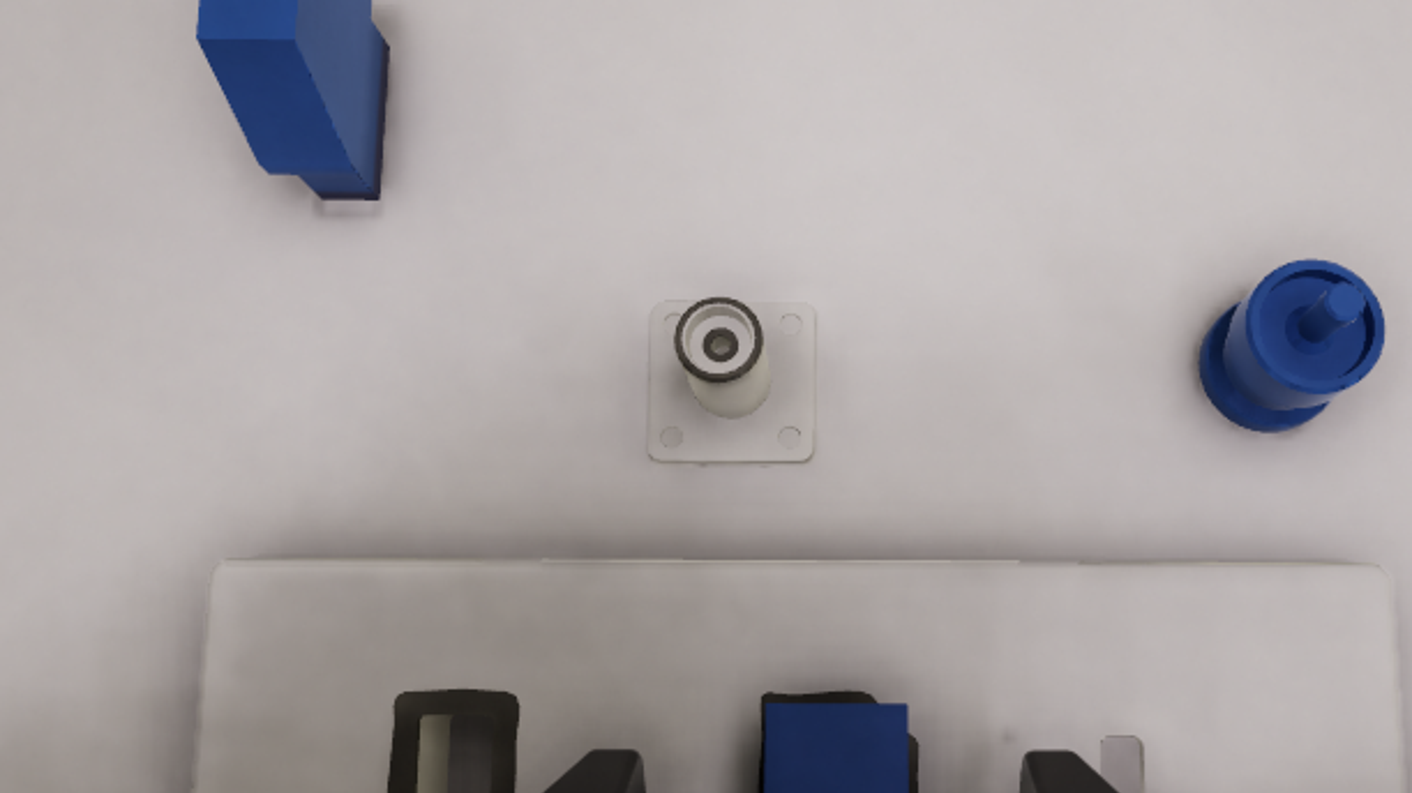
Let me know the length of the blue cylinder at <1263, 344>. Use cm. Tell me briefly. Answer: The real-world length of the blue cylinder at <1263, 344> comes to approximately 2 centimetres.
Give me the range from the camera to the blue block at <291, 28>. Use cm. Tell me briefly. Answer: The blue block at <291, 28> lies at roughly 12 centimetres from the camera.
